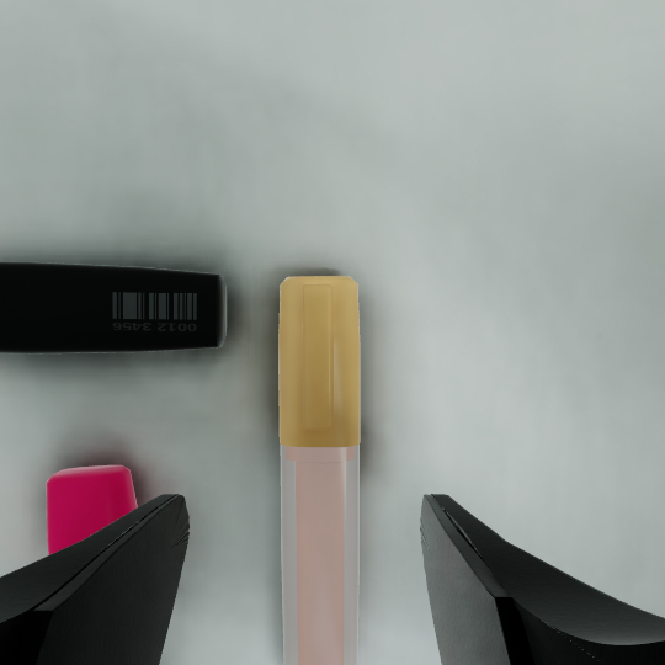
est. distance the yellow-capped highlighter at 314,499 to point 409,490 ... 3 centimeters
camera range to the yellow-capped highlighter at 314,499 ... 16 centimeters
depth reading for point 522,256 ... 18 centimeters
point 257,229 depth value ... 18 centimeters
